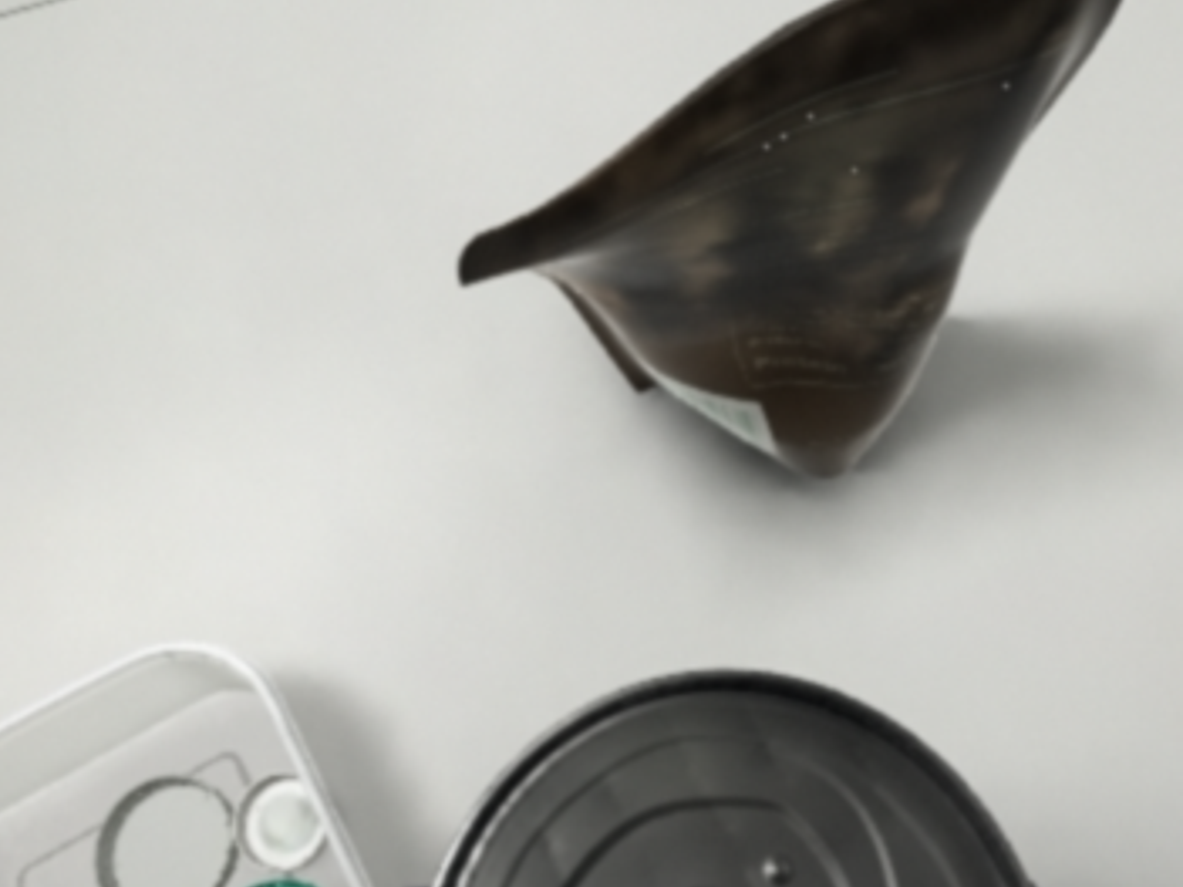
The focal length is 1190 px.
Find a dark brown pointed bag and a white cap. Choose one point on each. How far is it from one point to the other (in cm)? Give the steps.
Dark brown pointed bag: at (898, 116), depth ≈ 25.7 cm
White cap: at (146, 868), depth ≈ 35.4 cm
Offset in the image plane ≈ 28.5 cm
Depth offset = 35.4 - 25.7 = 9.7 cm
Total distance = √(offset in the image plane² + depth offset²) = √(28.5² + 9.7²) = 30.1 cm
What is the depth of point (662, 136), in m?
0.244
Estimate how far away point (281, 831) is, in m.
0.358
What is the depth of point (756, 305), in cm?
33.5
